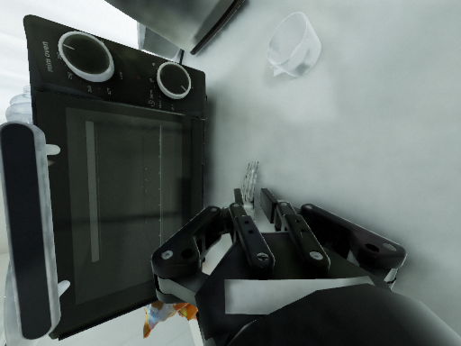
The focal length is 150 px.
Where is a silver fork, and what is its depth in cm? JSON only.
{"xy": [247, 206], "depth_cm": 17.5}
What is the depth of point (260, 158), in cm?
17.6
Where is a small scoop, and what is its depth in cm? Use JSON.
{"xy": [299, 50], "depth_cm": 10.8}
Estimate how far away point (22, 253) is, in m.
0.133
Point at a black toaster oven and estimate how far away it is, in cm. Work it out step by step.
Location: (116, 182)
Edge pixels: (95, 326), (106, 38)
Apparent size = sqrt((106 - 95)**2 + (326 - 38)**2) = 288 px
Physical size ~ 36.0 cm
Depth = focal length * physical size / apparent size = 150 * 36.0 / 288 = 18.8 cm
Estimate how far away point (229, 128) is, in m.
0.223
